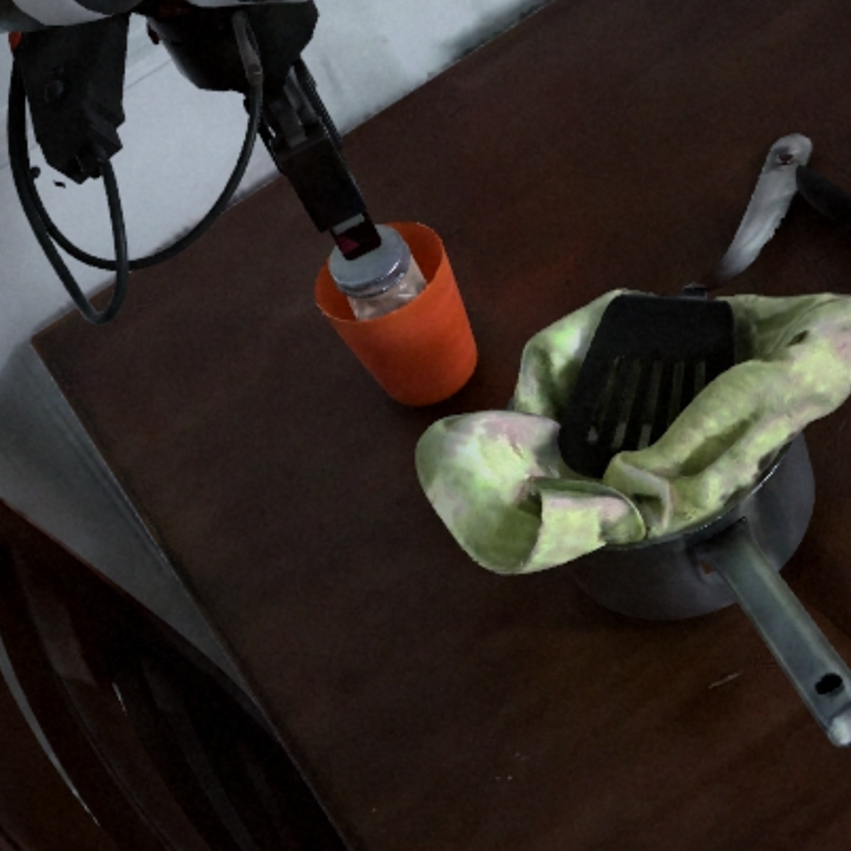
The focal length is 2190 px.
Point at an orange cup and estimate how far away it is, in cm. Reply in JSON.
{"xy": [428, 329], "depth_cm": 118.5}
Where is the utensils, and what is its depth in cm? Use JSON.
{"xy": [813, 189], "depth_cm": 121.2}
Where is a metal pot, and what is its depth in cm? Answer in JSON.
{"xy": [703, 553], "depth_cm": 99.9}
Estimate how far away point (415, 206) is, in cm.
136.3
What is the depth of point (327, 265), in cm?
121.6
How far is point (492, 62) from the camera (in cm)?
143.9
